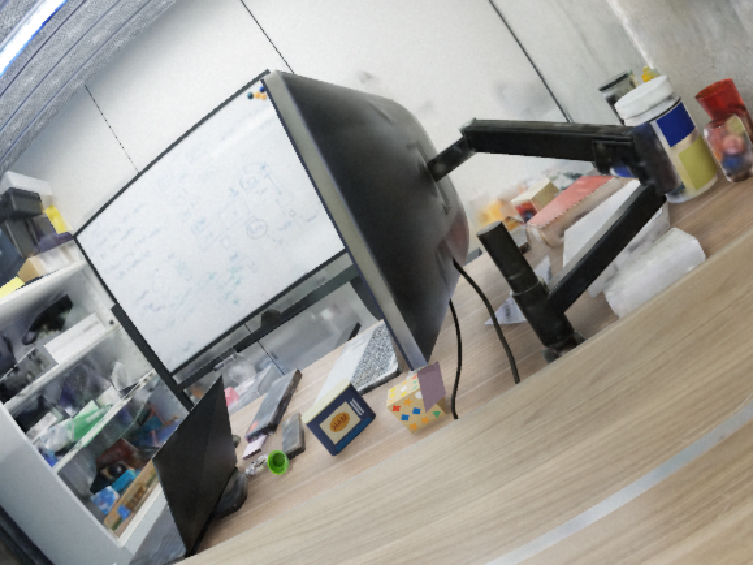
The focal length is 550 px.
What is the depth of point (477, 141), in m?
0.834
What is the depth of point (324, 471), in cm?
82.0
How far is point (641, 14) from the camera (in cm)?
106.4
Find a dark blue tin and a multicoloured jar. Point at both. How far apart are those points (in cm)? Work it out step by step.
Dark blue tin: at (328, 421), depth ≈ 84.9 cm
Multicoloured jar: at (738, 150), depth ≈ 77.3 cm
Offset across the image ≈ 78.4 cm
Depth offset = 84.9 − 77.3 = 7.6 cm
Distance = √(offset across the image² + depth offset²) = √(78.4² + 7.6²) = 78.8 cm
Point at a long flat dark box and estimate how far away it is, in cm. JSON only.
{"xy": [263, 418], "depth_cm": 118.8}
